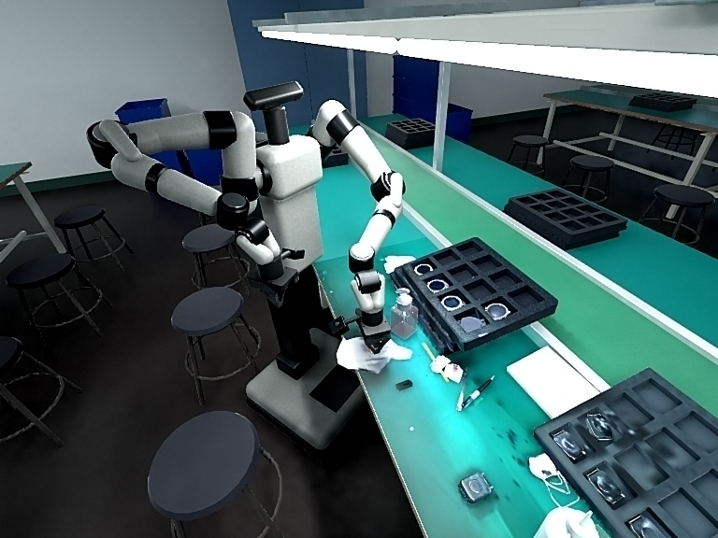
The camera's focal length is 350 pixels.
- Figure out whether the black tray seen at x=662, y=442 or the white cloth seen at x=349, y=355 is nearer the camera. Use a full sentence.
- For the white cloth seen at x=349, y=355 versus the black tray seen at x=662, y=442, closer to the camera is the black tray.
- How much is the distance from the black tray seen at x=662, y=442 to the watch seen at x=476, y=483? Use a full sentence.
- A string stretched from the black tray seen at x=662, y=442 to the watch seen at x=476, y=483 would measure 36.7cm.
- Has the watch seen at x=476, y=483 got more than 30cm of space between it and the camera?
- yep
